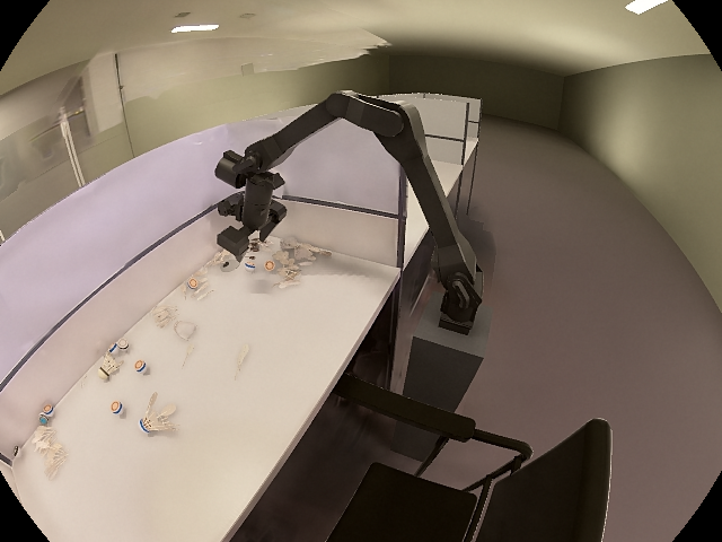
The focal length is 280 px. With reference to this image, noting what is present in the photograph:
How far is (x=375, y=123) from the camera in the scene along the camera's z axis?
1.109ft

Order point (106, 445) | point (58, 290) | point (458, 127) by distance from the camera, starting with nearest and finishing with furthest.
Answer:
point (106, 445), point (58, 290), point (458, 127)

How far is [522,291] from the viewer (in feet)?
5.50

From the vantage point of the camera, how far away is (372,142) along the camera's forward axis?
1.676 feet

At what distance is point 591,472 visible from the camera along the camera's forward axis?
0.601ft

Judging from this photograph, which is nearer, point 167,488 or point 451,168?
point 167,488

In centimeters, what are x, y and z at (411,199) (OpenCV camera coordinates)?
(18.3, -26.2, 100.5)

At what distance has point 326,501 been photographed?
0.80m

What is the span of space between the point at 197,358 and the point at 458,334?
50.8 cm

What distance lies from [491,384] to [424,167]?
1.18m

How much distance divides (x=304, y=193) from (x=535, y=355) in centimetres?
138.9

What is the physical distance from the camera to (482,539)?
0.33 meters

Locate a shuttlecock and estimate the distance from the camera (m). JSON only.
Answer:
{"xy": [142, 424], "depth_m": 0.324}

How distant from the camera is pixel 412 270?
6.208ft

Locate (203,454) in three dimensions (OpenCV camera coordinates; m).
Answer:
(-0.241, 0.280, 0.325)

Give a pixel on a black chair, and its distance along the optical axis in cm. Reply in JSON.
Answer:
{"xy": [546, 512], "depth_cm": 21.3}

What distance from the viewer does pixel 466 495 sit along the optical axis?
47.7cm

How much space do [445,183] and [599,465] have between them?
1.13m

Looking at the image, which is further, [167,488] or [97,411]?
[97,411]
